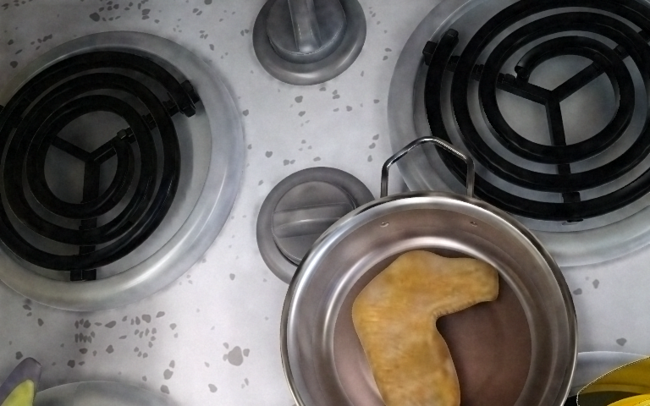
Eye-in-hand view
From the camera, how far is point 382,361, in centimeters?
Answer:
Maybe 22.2 cm.
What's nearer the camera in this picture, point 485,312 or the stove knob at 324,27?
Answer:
Point 485,312 is closest.
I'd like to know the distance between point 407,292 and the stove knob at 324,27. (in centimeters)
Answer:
It comes to 12.6 cm.
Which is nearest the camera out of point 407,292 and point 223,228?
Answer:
Should be point 407,292.
